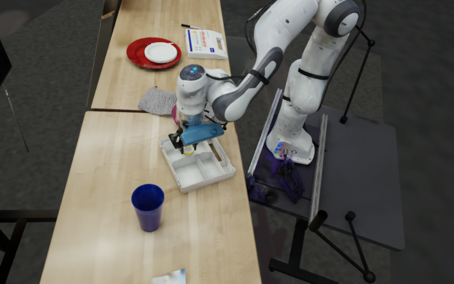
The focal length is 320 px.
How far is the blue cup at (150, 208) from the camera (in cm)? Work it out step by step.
True size: about 7.8 cm
Edge pixels: (134, 208), (162, 208)
Size in pixels = 162 - 134 = 28 px
Distance = focal length * true size / size in pixels = 320 * 7.8 / 28 = 89.1 cm
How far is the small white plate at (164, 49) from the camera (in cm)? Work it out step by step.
True size: about 15.4 cm
Edge pixels: (144, 52), (177, 52)
Size in pixels = 177 - 144 = 33 px
Distance = focal length * true size / size in pixels = 320 * 15.4 / 33 = 149.3 cm
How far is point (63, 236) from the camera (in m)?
0.932
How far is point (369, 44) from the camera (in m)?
1.502
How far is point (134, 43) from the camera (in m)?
1.577
